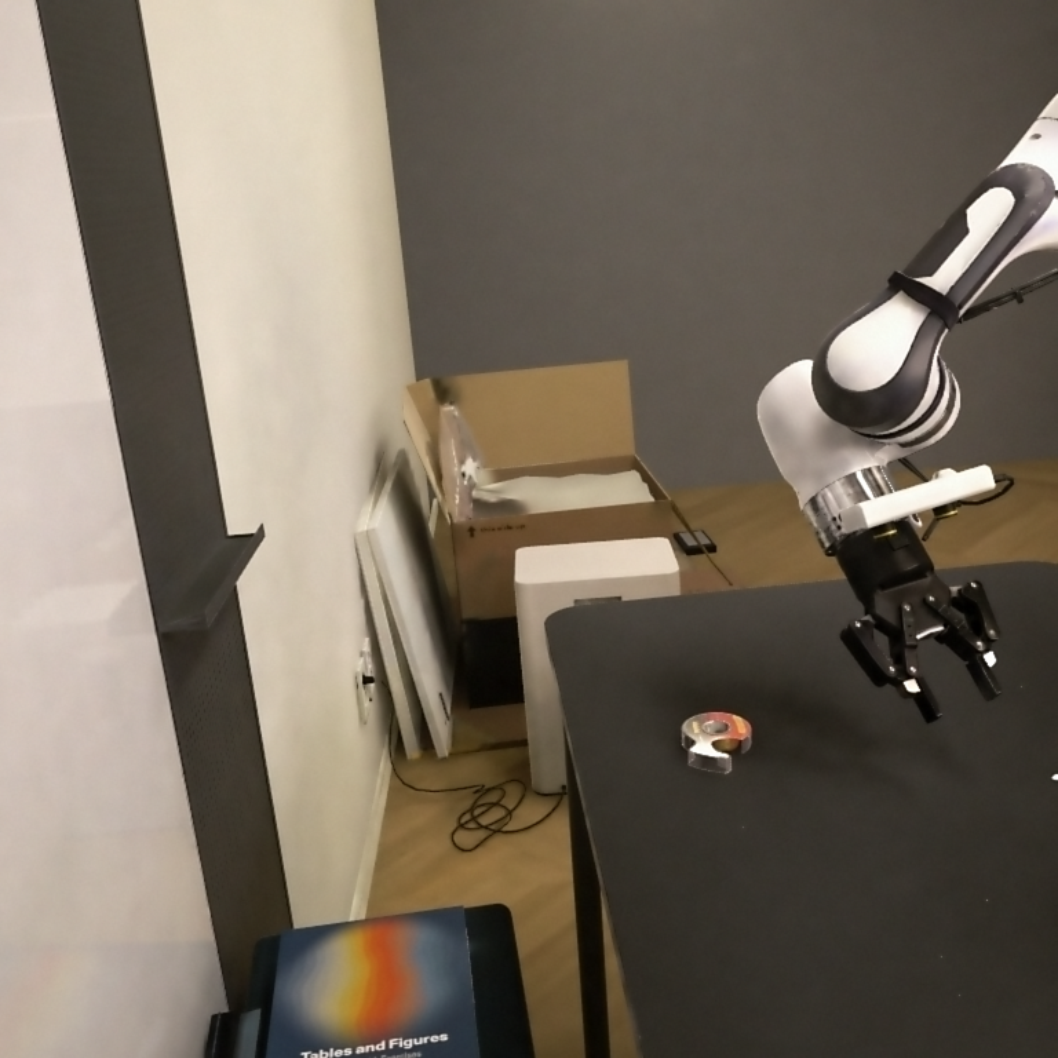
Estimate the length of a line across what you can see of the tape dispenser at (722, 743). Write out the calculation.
True size: about 6.7 cm
Edges: (682, 743), (751, 743)
Size in the image = 751 - 682 = 69 px
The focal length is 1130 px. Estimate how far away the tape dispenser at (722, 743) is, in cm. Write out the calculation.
Depth = focal length * true size / size in the image = 1130 * 6.7 / 69 = 109.7 cm
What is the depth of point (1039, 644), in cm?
126.7
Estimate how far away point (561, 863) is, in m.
2.226
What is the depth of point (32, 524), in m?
0.859
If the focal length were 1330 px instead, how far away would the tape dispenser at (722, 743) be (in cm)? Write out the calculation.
Depth = focal length * true size / size in the image = 1330 * 6.7 / 69 = 129.1 cm
